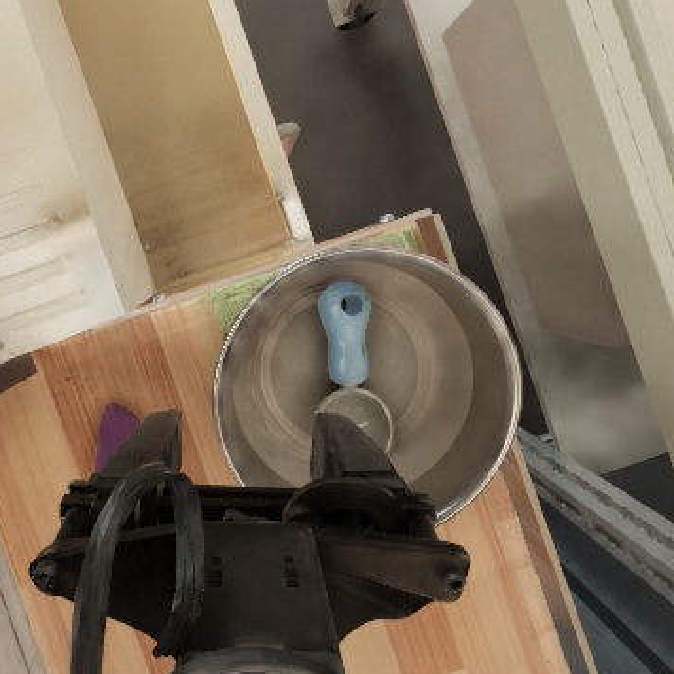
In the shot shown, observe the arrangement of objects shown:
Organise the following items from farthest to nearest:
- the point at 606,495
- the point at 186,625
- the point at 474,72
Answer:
the point at 606,495 → the point at 474,72 → the point at 186,625

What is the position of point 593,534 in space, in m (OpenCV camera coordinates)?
(0.229, 0.178, 0.587)

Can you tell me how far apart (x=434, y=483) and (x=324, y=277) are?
100 mm

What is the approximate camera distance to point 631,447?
69.3cm

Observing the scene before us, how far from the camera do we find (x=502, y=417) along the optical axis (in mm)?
233

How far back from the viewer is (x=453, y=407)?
0.264 metres

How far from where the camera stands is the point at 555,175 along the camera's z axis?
50.1 centimetres

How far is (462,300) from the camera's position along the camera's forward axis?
9.05 inches

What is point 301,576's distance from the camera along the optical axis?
0.112m

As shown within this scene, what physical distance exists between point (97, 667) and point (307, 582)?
0.044 meters

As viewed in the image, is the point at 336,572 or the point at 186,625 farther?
the point at 336,572

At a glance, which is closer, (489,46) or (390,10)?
(489,46)

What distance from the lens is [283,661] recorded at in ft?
0.275

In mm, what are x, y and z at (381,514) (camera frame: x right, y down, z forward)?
(9, 42, 141)

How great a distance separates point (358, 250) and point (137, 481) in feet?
0.450

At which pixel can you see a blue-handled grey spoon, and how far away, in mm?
(358,303), 243 mm

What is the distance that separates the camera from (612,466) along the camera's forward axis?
692 mm

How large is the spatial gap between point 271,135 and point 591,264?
0.323 m
